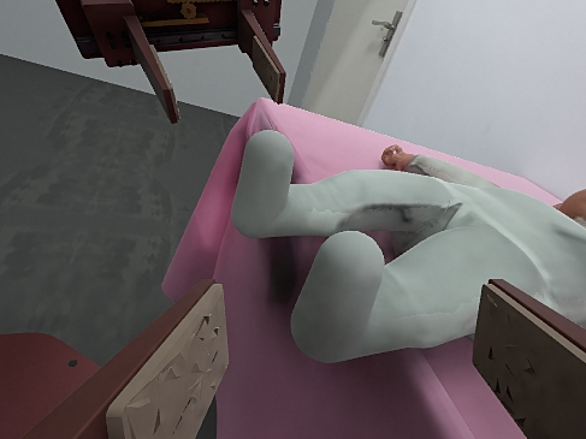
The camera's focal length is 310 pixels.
the point at <74, 13> sideways correction - Left: 15.5 cm
gripper-closest of the point at <114, 17> and the point at <157, 76> - The point at <157, 76>
EE vertical move in image to aim at the point at <74, 13> - Up
